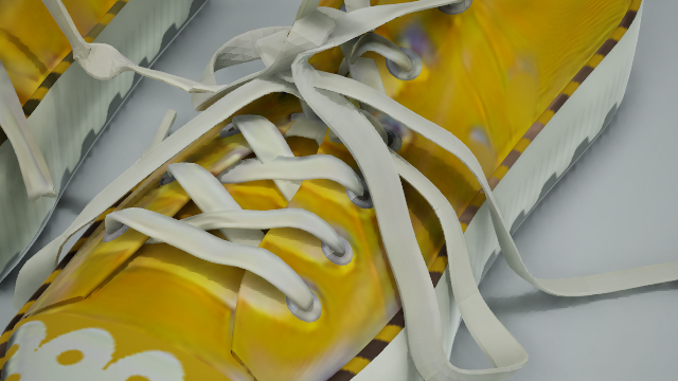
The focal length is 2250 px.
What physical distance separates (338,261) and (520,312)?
2.68 inches

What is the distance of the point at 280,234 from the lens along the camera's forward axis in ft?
1.547

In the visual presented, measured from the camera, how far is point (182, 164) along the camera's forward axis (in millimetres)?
487

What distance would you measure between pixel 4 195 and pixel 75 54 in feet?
0.123

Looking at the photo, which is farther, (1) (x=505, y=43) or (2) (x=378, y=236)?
(1) (x=505, y=43)

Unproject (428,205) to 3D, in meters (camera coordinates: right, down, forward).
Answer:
(0.020, 0.003, 0.494)

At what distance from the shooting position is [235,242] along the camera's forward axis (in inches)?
18.51

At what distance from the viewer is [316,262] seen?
1.546 ft

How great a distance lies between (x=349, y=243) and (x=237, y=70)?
0.137m

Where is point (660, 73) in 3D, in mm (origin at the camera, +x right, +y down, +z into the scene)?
(85, -31, 592)

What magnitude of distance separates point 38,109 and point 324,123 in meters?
0.080

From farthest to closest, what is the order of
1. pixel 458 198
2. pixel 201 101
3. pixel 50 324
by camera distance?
pixel 201 101 > pixel 458 198 > pixel 50 324

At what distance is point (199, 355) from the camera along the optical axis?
451 mm

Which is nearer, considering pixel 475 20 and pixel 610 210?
pixel 475 20

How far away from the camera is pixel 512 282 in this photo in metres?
0.533

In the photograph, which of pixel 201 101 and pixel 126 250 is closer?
pixel 126 250

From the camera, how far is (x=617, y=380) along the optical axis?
50.6cm

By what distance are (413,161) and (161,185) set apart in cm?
5.6

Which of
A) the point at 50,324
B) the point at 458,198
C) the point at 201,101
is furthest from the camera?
the point at 201,101

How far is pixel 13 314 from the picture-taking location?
0.535 metres

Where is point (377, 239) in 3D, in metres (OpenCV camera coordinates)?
(0.008, 0.011, 0.483)

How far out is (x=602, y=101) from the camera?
557mm
